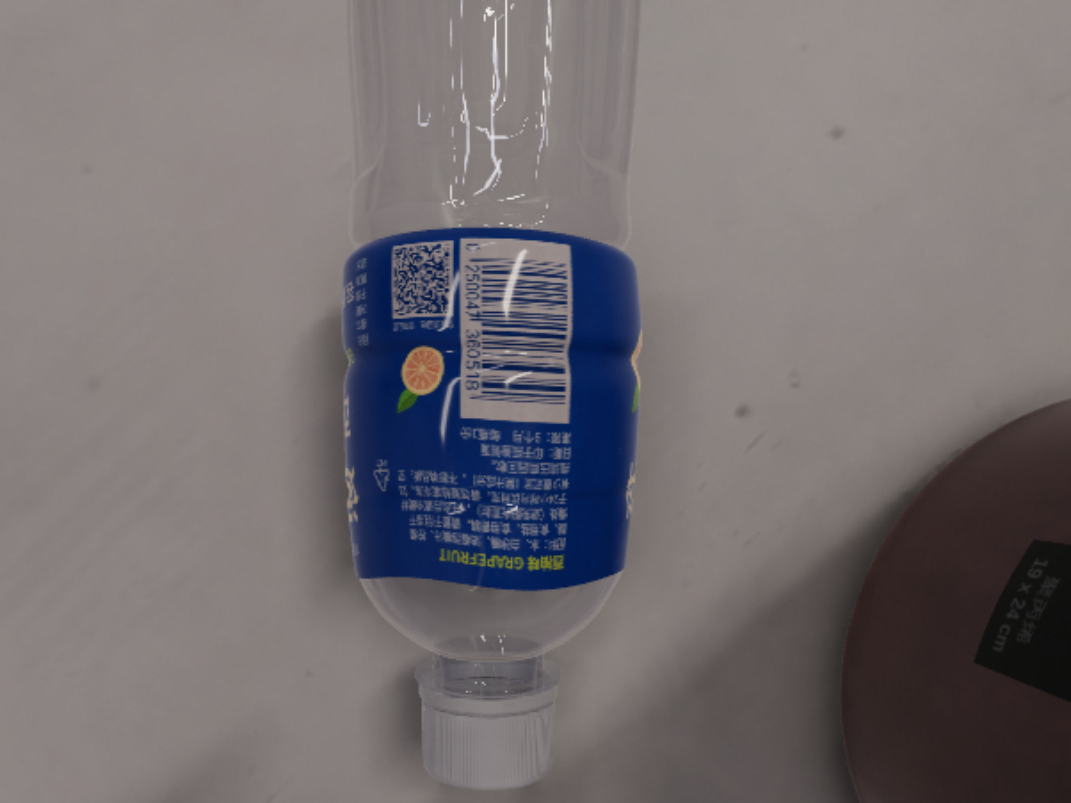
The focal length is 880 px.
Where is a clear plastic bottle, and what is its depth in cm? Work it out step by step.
Location: (461, 342)
Opposite edges: (343, 264), (634, 264)
Apparent span = 634 - 343 = 291 px
Physical span: about 5.9 cm
Distance from the camera = focal length * physical span / apparent span = 880 * 5.9 / 291 = 17.8 cm
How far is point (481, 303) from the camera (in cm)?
16.1
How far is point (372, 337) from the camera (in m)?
0.172
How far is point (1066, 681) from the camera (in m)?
0.152
